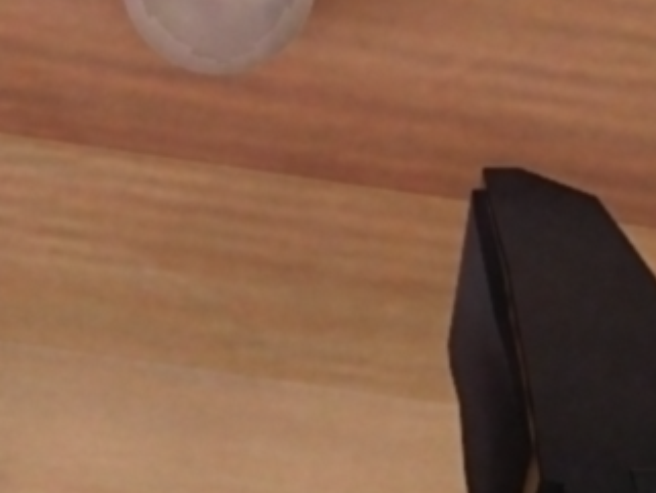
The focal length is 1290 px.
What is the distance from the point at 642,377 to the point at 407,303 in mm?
96

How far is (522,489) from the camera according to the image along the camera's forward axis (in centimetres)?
9.9

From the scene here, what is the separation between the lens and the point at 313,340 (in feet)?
0.643

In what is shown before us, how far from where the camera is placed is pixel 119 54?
0.600 feet

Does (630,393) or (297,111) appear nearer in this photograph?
(630,393)

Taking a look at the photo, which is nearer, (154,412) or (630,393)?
(630,393)

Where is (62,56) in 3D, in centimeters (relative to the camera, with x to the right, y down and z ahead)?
(-3.8, -2.7, 18.2)

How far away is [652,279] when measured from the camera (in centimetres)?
10.9

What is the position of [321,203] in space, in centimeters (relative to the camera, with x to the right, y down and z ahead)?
(-0.1, -0.6, 19.1)

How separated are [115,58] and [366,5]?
0.121 feet

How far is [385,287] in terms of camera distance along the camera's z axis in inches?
7.66

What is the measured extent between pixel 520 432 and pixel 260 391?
0.338 feet

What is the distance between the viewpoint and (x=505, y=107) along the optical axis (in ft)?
0.620

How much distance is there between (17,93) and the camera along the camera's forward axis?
183 mm

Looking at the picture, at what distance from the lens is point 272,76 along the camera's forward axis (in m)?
0.185

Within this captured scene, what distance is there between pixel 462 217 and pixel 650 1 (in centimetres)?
4.1

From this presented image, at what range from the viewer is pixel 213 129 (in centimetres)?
18.7

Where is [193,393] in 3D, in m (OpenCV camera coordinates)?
(-0.020, 0.022, 0.197)

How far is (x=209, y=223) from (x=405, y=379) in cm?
3.8

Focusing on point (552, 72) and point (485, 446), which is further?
point (552, 72)
